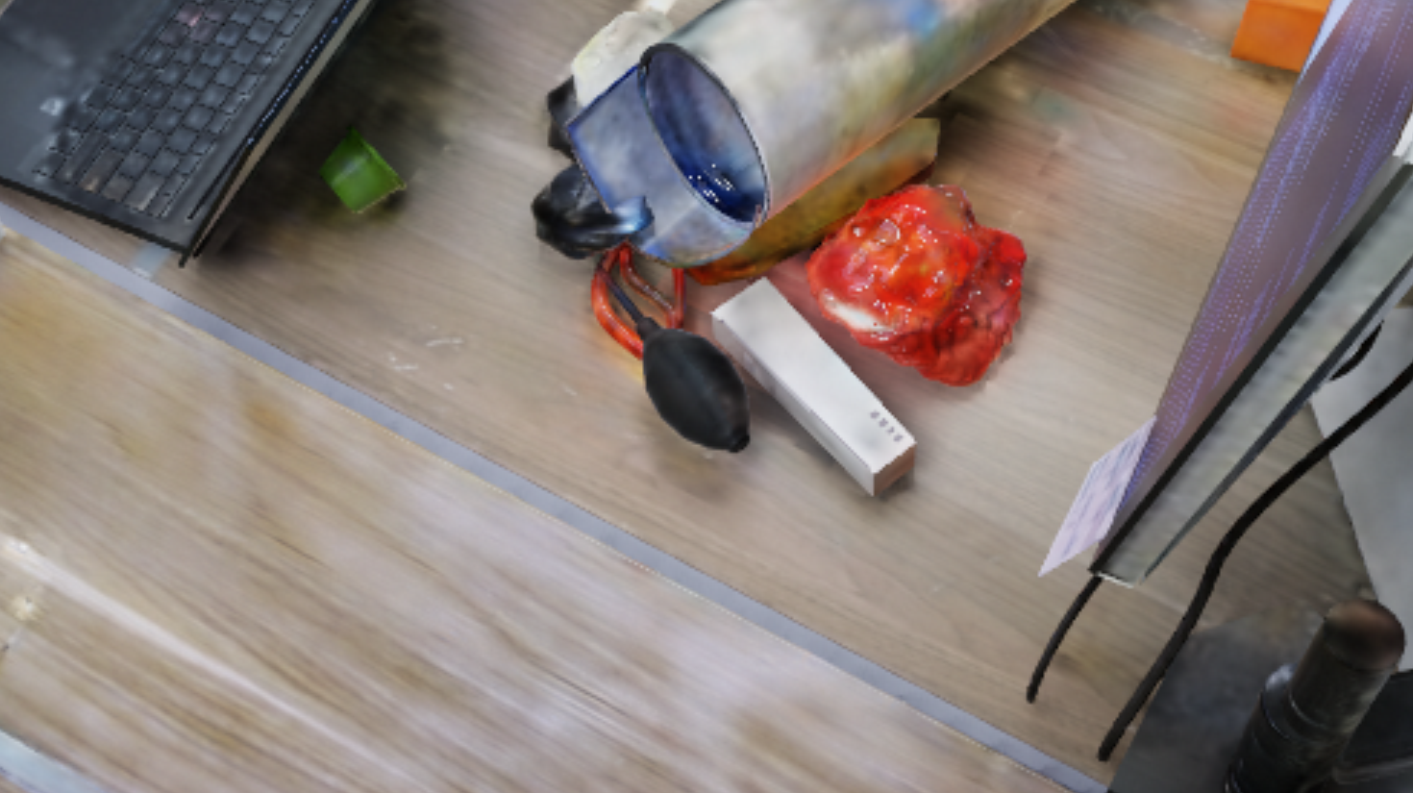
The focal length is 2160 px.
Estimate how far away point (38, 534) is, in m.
1.229
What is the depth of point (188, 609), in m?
1.199
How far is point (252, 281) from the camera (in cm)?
135.7
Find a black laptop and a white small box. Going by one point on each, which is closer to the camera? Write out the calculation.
Black laptop: at (113, 61), depth ~ 143.6 cm
White small box: at (788, 338), depth ~ 126.8 cm
Depths: 126.8 < 143.6
Closer to the camera: white small box
